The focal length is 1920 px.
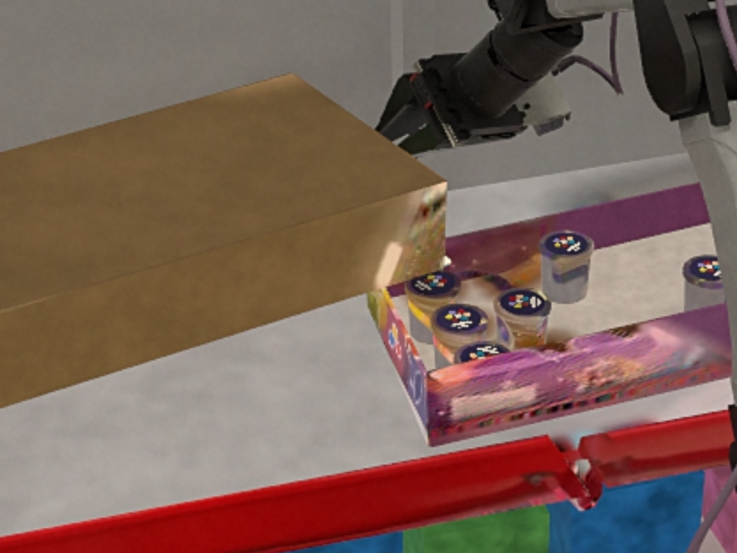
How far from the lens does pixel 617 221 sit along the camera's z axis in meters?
1.76

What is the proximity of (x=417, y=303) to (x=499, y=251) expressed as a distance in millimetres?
135

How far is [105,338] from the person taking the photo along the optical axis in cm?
142.1

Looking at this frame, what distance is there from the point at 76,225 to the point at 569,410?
1.383 feet

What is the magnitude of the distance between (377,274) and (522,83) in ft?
0.64

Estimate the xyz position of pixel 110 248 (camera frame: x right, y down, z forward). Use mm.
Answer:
(-194, -21, 1441)

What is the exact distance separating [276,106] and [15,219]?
0.28m

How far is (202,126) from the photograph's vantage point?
1.62 metres

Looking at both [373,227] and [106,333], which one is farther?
[373,227]

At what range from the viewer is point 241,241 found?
1.45 meters

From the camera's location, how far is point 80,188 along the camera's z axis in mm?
1522

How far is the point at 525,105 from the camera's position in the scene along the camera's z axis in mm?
1634

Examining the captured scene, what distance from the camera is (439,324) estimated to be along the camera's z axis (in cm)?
157.8

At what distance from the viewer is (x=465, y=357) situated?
153.5cm

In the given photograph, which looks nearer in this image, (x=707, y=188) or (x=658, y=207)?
(x=707, y=188)

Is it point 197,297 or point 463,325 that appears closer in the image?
point 197,297

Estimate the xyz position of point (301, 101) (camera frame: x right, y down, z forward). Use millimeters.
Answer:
(-58, -151, 1664)

